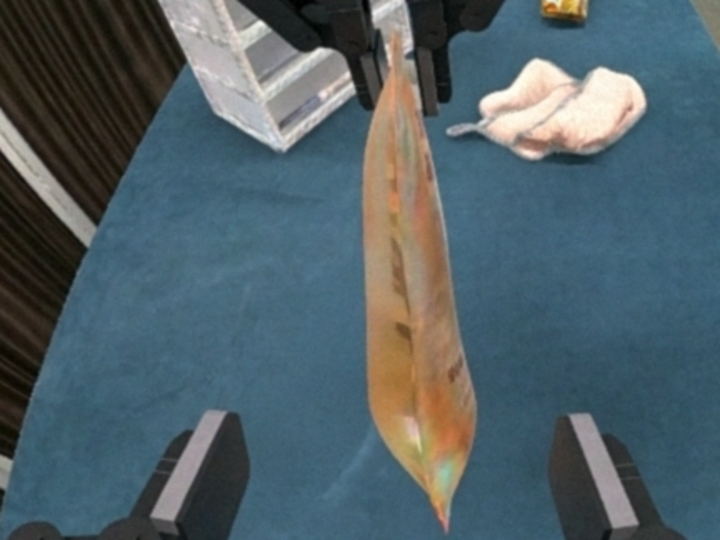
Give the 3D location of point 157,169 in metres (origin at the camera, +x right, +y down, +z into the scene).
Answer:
(-0.230, -0.109, 0.568)

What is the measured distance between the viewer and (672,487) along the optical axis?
0.933 ft

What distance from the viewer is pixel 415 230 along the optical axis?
159mm

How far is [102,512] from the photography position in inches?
14.32

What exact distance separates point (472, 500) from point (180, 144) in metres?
0.482

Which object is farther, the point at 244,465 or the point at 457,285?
the point at 457,285

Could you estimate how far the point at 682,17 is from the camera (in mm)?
527

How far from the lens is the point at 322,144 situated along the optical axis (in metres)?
0.526

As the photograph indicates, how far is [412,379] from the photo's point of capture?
169 mm

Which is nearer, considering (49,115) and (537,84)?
(537,84)

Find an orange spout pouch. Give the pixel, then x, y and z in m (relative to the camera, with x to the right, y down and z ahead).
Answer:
[420,409], at (0.020, 0.047, 0.174)

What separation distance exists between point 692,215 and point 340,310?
0.993 ft

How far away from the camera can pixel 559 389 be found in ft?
1.122

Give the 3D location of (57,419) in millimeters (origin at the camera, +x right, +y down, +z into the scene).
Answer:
(-273, 138, 419)

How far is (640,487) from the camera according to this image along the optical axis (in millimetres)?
91

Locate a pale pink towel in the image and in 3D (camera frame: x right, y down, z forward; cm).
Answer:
[597,112], at (21.3, -14.1, 43.3)

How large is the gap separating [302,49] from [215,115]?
1.428 feet

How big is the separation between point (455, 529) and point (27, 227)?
1007 millimetres

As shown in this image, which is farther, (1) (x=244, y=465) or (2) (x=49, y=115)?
(2) (x=49, y=115)
